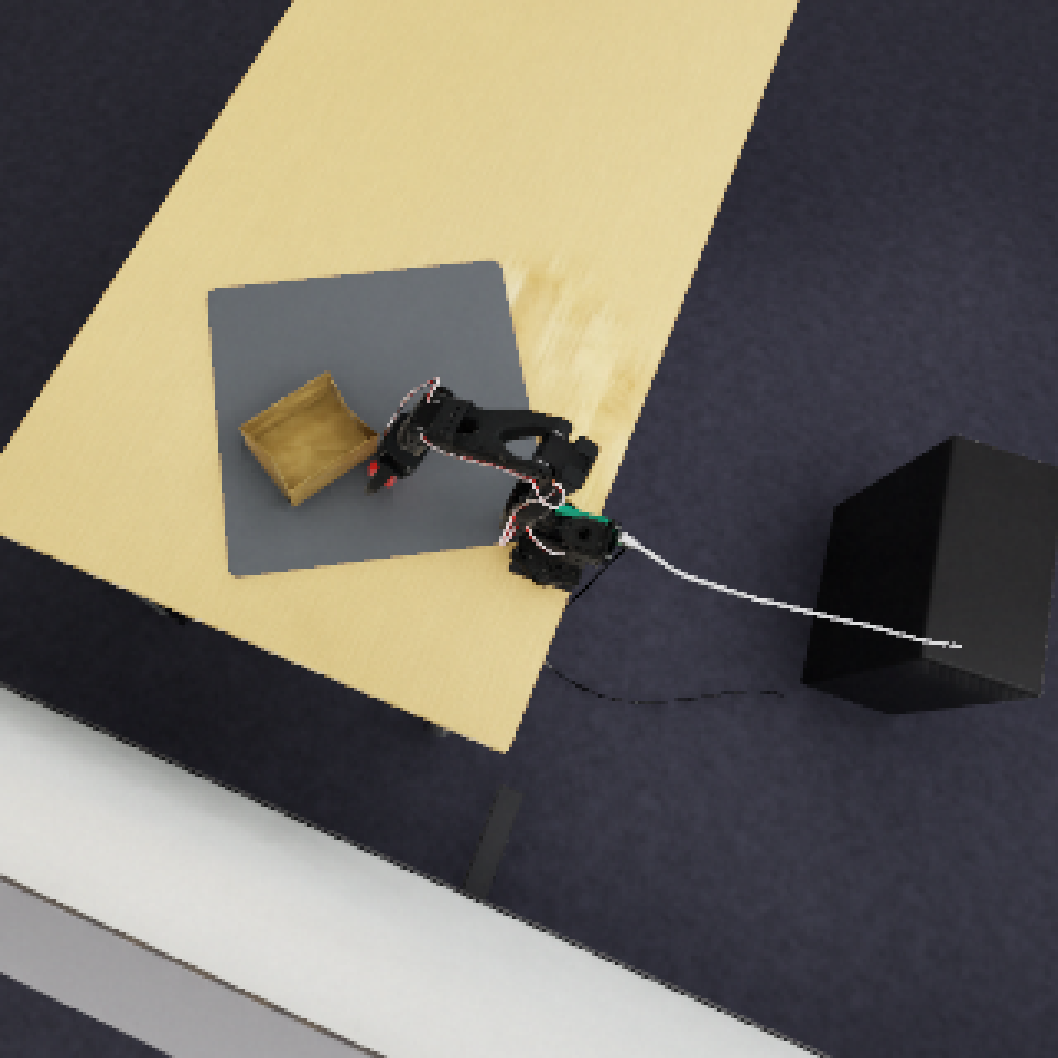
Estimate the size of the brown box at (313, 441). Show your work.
Physical span ≈ 11.6 cm
Edge pixels: (284, 397), (336, 475)
Span in the image = sqrt((336 - 284)^2 + (475 - 397)^2) = 94 px
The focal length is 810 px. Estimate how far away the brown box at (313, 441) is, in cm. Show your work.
Distance = focal length * physical span / span in the image = 810 * 11.6 / 94 = 100.0 cm
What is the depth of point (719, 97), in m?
1.189
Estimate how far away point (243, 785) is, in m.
1.588
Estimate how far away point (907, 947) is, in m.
1.544
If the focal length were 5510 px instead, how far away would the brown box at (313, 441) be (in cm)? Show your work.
Distance = focal length * physical span / span in the image = 5510 * 11.6 / 94 = 680.0 cm
